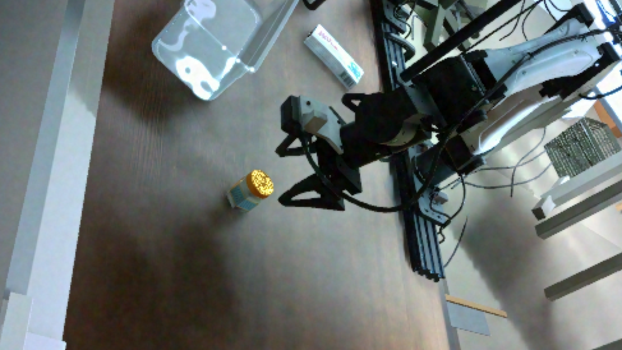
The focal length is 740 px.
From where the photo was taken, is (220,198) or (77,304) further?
(220,198)

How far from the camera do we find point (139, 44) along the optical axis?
1020 mm

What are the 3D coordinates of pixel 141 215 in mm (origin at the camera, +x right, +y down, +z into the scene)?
(-198, 47, 868)

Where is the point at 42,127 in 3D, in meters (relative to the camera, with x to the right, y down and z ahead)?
(-0.122, -0.022, 0.337)

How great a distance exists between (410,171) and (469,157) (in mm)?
128

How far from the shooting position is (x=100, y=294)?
30.52 inches

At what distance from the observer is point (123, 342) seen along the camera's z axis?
30.12 inches

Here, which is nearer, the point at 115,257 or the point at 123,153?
the point at 115,257

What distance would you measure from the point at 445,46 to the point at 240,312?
0.744 meters

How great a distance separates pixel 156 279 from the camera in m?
0.837

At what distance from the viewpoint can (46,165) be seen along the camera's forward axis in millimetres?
328

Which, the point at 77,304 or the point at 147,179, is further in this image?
the point at 147,179

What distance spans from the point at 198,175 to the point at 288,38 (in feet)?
1.399

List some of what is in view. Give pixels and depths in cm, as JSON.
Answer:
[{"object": "clear plastic container", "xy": [190, 47], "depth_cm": 99.8}, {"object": "small container", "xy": [236, 201], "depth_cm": 97.6}]

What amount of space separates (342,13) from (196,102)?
56.9cm

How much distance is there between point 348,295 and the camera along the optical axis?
3.481 feet

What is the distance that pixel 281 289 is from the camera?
971 mm

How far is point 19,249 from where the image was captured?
0.299m
